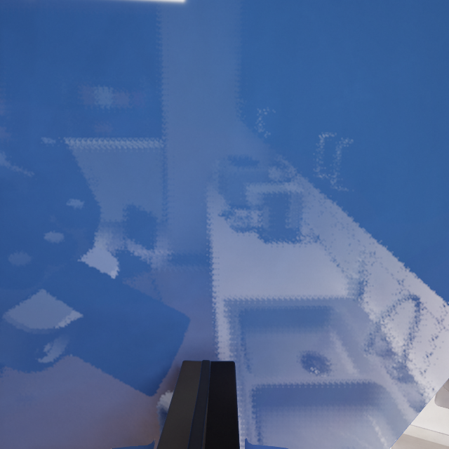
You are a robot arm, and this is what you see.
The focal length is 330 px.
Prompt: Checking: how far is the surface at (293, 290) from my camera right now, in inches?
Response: about 4.0 inches

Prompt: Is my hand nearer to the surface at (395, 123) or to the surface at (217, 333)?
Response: the surface at (217, 333)

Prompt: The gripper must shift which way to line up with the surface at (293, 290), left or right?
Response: right

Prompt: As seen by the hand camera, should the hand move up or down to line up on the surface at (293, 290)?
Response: up

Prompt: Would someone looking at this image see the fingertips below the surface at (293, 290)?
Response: yes

